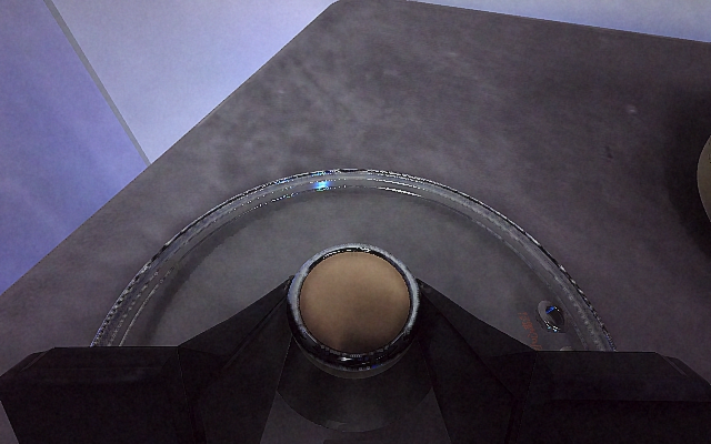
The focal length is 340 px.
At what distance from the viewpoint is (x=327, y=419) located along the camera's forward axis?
0.11 m

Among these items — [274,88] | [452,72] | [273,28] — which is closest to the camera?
[274,88]

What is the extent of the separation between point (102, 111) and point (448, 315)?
3.692ft

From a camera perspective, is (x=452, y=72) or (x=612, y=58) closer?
(x=452, y=72)

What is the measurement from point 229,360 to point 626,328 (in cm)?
21.1

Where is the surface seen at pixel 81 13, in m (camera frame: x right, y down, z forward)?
(-0.582, -0.443, 0.717)

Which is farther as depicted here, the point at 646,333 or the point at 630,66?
the point at 630,66

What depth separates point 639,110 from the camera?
0.32m

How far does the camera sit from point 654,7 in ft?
1.35

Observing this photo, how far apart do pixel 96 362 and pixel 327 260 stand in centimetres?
7.4

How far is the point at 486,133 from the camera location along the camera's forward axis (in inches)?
11.58

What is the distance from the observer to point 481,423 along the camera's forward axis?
0.08 m

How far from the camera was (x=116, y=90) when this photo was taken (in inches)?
34.05

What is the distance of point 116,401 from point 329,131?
10.29 inches

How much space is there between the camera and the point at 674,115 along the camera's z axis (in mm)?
315

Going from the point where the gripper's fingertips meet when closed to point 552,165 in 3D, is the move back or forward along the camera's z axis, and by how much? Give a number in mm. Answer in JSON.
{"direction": "forward", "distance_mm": 134}

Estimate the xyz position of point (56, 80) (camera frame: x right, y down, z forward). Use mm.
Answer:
(-699, -331, 787)

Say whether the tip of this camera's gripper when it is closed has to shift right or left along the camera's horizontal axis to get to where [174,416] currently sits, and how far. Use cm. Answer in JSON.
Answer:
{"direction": "left", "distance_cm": 3.1}

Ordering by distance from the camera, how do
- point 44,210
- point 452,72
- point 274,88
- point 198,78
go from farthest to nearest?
point 44,210
point 198,78
point 452,72
point 274,88

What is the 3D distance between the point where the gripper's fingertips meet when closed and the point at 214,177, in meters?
0.17

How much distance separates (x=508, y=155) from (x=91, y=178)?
1077mm

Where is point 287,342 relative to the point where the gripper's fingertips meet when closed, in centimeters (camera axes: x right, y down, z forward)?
(-2.3, 1.3, -1.9)

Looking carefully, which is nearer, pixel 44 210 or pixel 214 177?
pixel 214 177

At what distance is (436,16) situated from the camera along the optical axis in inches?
17.89

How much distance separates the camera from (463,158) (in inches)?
10.77

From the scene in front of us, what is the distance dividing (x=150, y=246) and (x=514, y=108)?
0.33m

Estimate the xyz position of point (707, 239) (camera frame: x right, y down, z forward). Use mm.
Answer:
(235, 12, 225)
